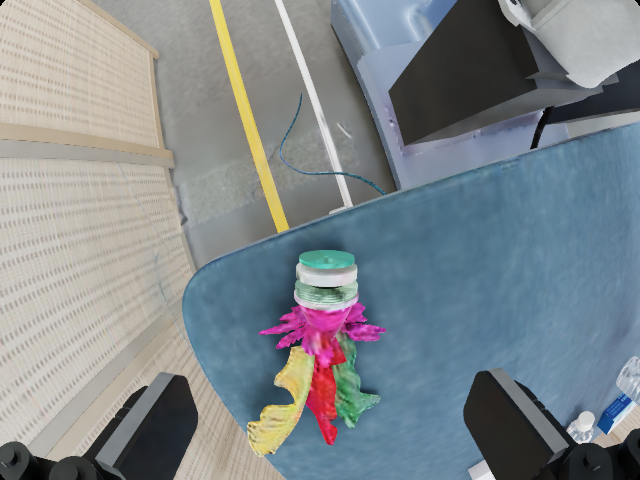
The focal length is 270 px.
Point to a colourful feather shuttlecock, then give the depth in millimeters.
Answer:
(308,375), 180 millimeters

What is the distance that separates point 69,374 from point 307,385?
48.1 cm

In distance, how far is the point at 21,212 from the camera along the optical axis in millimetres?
267

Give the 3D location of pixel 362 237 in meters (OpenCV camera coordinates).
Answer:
(0.030, -0.002, 0.190)

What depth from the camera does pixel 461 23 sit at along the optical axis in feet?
0.732

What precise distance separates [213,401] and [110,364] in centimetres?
48.1

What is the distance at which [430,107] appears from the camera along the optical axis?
40.0cm

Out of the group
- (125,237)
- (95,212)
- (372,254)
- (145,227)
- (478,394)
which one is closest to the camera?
(478,394)

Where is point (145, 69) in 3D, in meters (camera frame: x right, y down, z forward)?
(-0.637, -0.623, 0.717)

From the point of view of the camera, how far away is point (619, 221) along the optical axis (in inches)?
7.36

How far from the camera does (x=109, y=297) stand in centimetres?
47.2

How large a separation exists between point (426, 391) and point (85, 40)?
101.4 centimetres

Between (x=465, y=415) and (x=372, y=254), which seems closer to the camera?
(x=465, y=415)

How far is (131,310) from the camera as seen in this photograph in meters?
0.538

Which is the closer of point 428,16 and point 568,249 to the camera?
point 568,249

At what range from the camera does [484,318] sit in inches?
8.03

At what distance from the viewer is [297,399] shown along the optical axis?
0.593 ft

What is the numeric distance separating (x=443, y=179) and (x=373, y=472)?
33.6cm
